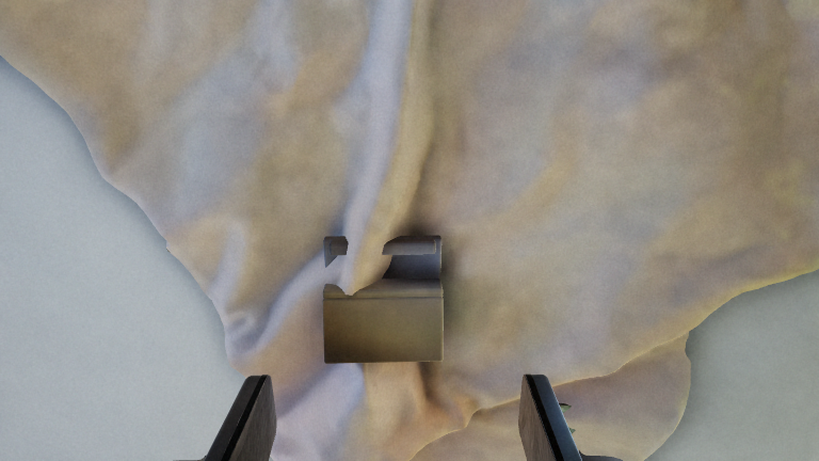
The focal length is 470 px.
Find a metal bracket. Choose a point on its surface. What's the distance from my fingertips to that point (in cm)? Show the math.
Where the fingertips would meet: at (397, 384), depth ≈ 14.2 cm
Metal bracket: at (407, 334), depth ≈ 16.8 cm
Forward = object depth - fingertip depth = 16.8 - 14.2 = 2.6 cm
Right of the fingertips ≈ 0.3 cm
Down from the fingertips ≈ -0.9 cm
Distance = √(forward² + right² + down²) = √(2.6² + 0.3² + (-0.9)²) = 2.8 cm
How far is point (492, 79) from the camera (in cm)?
15.6
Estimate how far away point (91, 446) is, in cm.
22.1
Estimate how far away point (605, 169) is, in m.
0.165
